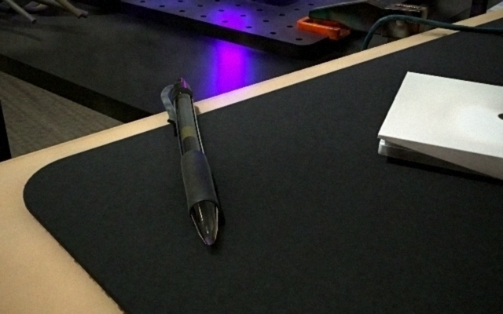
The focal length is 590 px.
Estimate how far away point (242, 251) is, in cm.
20.1
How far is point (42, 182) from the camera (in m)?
0.237
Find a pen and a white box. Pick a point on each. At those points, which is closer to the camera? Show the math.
Pen: at (200, 180), depth ≈ 22.1 cm
White box: at (467, 114), depth ≈ 27.5 cm
Comparison: 22.1 < 27.5
Closer: pen
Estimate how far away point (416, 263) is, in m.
0.198
